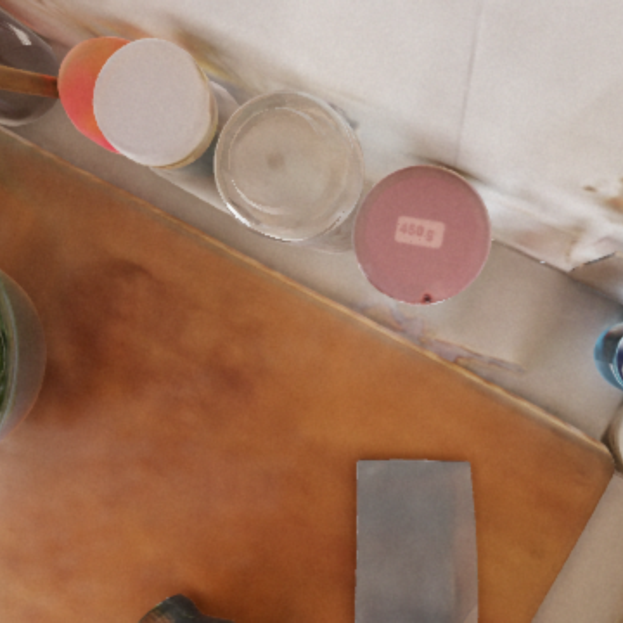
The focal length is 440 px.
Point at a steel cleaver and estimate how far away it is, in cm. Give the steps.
Pixel: (416, 565)
Edges: (356, 540), (475, 540)
Span in the image = 475 - 356 = 119 px
Actual span ~ 10.0 cm
Distance = focal length * actual span / span in the image = 440 * 10.0 / 119 = 37.0 cm
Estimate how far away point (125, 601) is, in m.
0.418
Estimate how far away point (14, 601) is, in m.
0.436
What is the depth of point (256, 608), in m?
0.399
